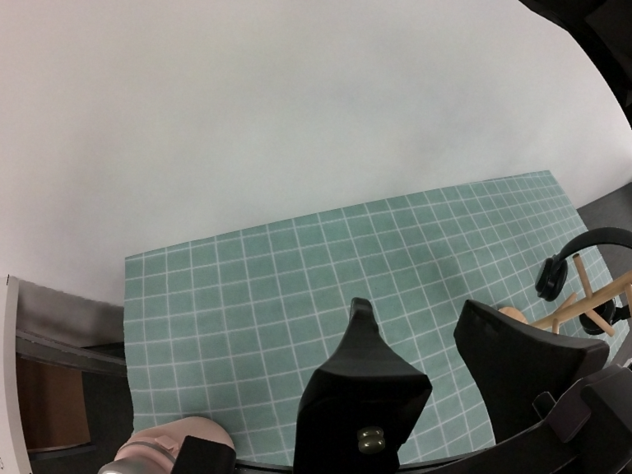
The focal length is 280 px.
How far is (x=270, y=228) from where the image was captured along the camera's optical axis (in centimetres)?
48.2

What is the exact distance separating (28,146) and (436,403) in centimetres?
66.0

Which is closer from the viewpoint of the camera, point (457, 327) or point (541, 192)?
point (457, 327)

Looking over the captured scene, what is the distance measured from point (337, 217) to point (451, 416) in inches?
15.92

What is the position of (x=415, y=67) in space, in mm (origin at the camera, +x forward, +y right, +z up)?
(276, 122, 207)

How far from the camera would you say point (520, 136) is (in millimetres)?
461

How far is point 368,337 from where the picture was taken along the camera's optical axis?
7.4 centimetres

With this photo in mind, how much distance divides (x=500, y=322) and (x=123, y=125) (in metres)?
0.347

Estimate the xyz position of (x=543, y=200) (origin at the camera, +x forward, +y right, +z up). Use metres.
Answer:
(0.594, 0.649, 0.105)

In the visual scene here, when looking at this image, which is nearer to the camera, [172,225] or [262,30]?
[262,30]

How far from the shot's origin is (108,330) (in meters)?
0.771

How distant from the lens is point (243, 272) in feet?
1.448

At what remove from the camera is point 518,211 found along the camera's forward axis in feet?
1.835

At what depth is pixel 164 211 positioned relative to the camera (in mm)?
368

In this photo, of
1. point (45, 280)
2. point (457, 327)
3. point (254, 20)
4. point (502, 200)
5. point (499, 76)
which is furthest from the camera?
point (502, 200)

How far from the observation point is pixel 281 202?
444mm

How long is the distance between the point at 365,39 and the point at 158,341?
0.500m
